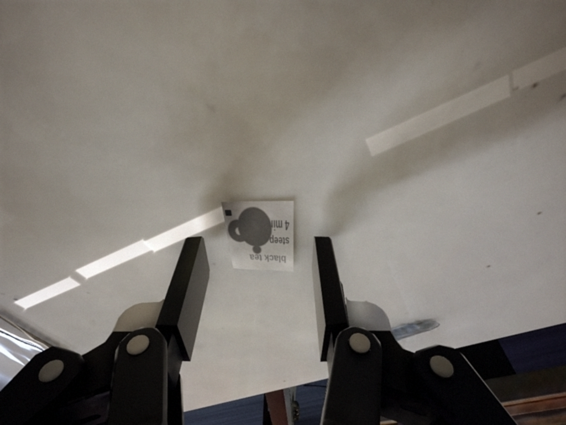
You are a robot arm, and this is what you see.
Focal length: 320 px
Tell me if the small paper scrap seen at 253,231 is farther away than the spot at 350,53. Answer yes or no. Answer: Yes.
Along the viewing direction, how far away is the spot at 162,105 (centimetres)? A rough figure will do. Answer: 10 centimetres.
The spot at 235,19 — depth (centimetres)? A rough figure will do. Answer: 8 centimetres.
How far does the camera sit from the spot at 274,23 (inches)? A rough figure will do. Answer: 3 inches.
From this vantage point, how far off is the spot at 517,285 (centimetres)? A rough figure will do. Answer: 15 centimetres.
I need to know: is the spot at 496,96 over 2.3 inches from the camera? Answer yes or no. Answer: Yes.
